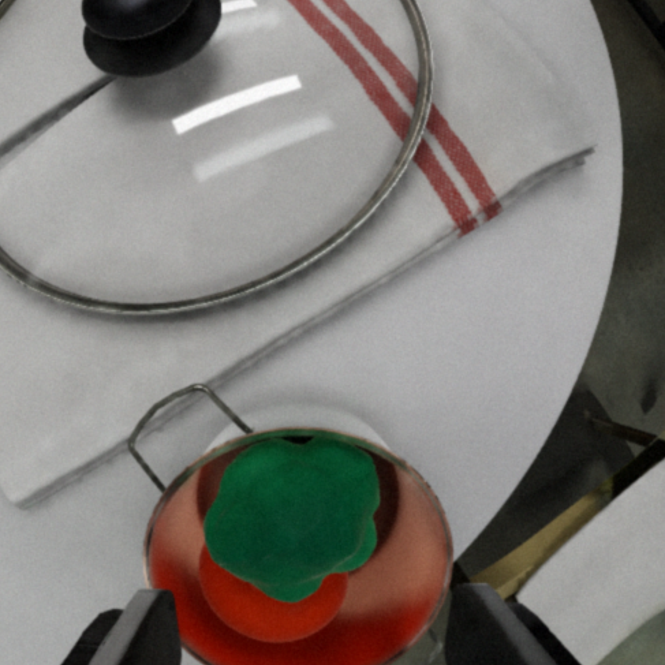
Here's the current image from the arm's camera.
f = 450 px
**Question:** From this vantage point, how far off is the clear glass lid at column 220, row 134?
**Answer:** 5.9 in

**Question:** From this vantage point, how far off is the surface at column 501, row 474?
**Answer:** 7.6 in

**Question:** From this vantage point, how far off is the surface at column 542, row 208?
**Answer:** 7.7 in

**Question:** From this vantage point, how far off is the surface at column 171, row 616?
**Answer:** 2.9 in

